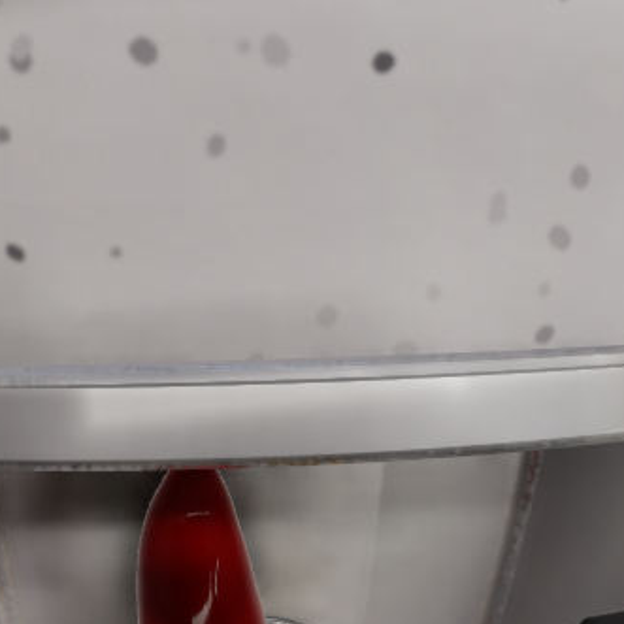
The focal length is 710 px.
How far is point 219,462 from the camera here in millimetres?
86

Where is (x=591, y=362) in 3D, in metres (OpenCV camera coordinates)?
(0.037, 0.007, 0.090)

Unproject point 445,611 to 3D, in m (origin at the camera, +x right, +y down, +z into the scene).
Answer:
(0.041, 0.085, 0.191)

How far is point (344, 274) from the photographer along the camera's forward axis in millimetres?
84

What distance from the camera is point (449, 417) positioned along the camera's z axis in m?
0.089

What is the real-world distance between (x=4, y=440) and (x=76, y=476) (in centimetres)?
8.4

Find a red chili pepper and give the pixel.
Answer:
[193, 541]

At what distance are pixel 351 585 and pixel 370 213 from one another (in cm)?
13.2

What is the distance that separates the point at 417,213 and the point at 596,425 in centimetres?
3.9

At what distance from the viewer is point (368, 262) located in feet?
0.274

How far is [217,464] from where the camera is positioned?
0.283 feet

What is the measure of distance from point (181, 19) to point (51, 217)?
27 millimetres

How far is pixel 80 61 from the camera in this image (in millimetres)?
71

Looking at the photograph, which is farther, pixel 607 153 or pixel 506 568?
pixel 506 568

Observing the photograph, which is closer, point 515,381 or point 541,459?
point 515,381

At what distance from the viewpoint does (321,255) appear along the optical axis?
8.2cm

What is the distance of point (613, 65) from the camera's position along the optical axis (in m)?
0.080
